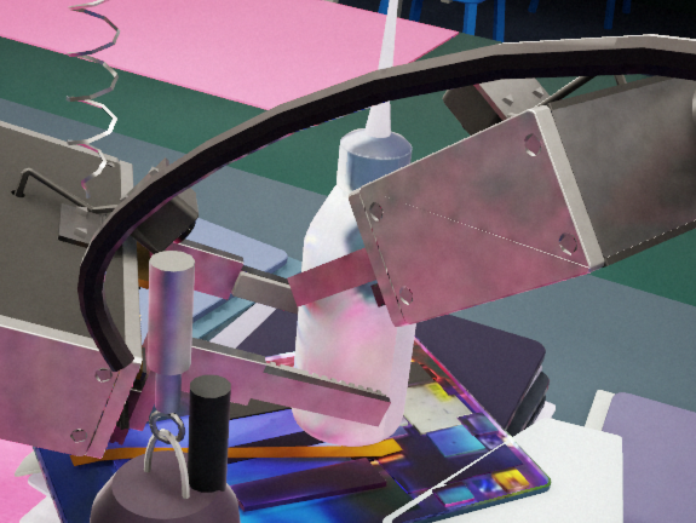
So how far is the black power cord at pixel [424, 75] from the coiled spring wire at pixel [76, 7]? About 2.8 inches.
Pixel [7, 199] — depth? About 16.6 inches.
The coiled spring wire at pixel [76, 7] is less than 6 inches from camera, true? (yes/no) No.
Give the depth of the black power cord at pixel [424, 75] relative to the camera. About 6.2 inches.
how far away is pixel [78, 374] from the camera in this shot About 14.2 inches.
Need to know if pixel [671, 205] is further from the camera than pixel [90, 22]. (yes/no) No.
